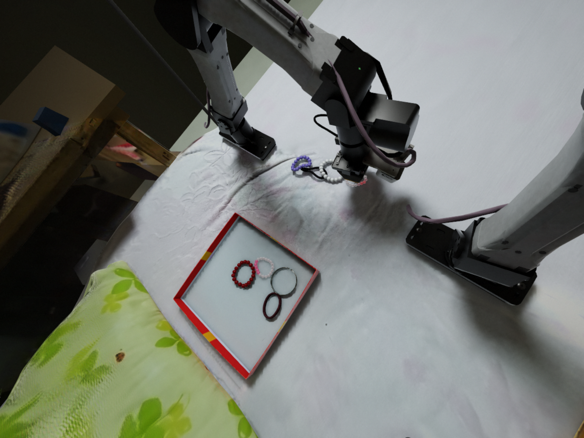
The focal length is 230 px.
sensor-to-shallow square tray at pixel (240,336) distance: 53 centimeters
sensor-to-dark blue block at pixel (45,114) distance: 55 centimeters
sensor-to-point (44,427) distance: 48 centimeters
